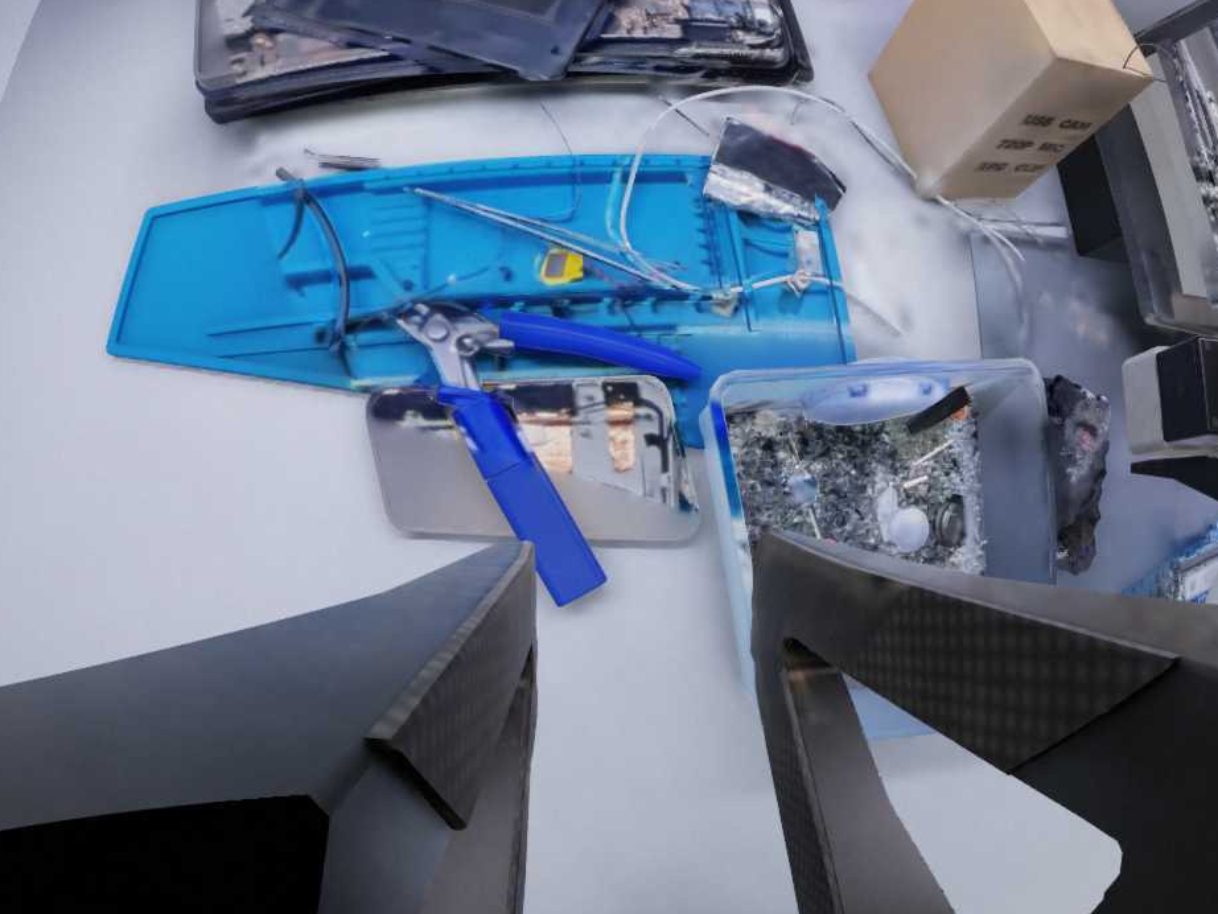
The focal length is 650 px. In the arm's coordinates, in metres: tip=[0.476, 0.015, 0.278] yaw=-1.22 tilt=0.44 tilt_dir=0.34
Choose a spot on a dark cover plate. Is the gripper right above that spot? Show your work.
Dark cover plate: at (515, 38)
Going straight down, the gripper lands at: (585, 529)
Gap right in the picture ≈ -0.030 m
Gap up in the picture ≈ 0.217 m
Picture right, in the arm's axes = (cos(yaw), sin(yaw)) = (cos(-1.22), sin(-1.22)) = (0.344, -0.939)
Picture up, in the arm's axes = (-sin(yaw), cos(yaw)) = (0.939, 0.344)
Move = gap right × picture right + gap up × picture up = -0.030 × (0.344, -0.939) + 0.217 × (0.939, 0.344) = (0.193, 0.103) m
Target = tip + move = (0.476, 0.015) + (0.193, 0.103) = (0.669, 0.118) m
Length of the move = √(0.193² + 0.103²) = 0.219 m
Lined up (within 0.02 m)? 0.219 ≥ 0.02, so no
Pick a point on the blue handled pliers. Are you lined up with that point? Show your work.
Blue handled pliers: at (492, 440)
Going straight down, the gripper lands at: (585, 529)
Gap right in the picture ≈ -0.038 m
Gap up in the picture ≈ 0.036 m
Picture right, in the arm's axes = (cos(yaw), sin(yaw)) = (cos(-1.22), sin(-1.22)) = (0.344, -0.939)
Picture up, in the arm's axes = (-sin(yaw), cos(yaw)) = (0.939, 0.344)
Move = gap right × picture right + gap up × picture up = -0.038 × (0.344, -0.939) + 0.036 × (0.939, 0.344) = (0.021, 0.048) m
Target = tip + move = (0.476, 0.015) + (0.021, 0.048) = (0.497, 0.063) m
Length of the move = √(0.021² + 0.048²) = 0.052 m
Lined up (within 0.02 m)? 0.052 ≥ 0.02, so no
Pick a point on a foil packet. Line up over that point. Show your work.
Foil packet: at (747, 156)
Going straight down, the gripper lands at: (585, 529)
Gap right in the picture ≈ 0.079 m
Gap up in the picture ≈ 0.176 m
Picture right, in the arm's axes = (cos(yaw), sin(yaw)) = (cos(-1.22), sin(-1.22)) = (0.344, -0.939)
Picture up, in the arm's axes = (-sin(yaw), cos(yaw)) = (0.939, 0.344)
Move = gap right × picture right + gap up × picture up = 0.079 × (0.344, -0.939) + 0.176 × (0.939, 0.344) = (0.192, -0.014) m
Target = tip + move = (0.476, 0.015) + (0.192, -0.014) = (0.668, 0.001) m
Length of the move = √(0.192² + (-0.014)²) = 0.193 m
Already lined up (within 0.02 m)? 0.193 ≥ 0.02, so no
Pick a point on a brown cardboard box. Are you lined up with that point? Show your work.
Brown cardboard box: at (976, 91)
Going straight down, the gripper lands at: (585, 529)
Gap right in the picture ≈ 0.177 m
Gap up in the picture ≈ 0.191 m
Picture right, in the arm's axes = (cos(yaw), sin(yaw)) = (cos(-1.22), sin(-1.22)) = (0.344, -0.939)
Picture up, in the arm's axes = (-sin(yaw), cos(yaw)) = (0.939, 0.344)
Move = gap right × picture right + gap up × picture up = 0.177 × (0.344, -0.939) + 0.191 × (0.939, 0.344) = (0.240, -0.100) m
Target = tip + move = (0.476, 0.015) + (0.240, -0.100) = (0.716, -0.085) m
Length of the move = √(0.240² + (-0.100)²) = 0.260 m
Lined up (within 0.02 m)? 0.260 ≥ 0.02, so no
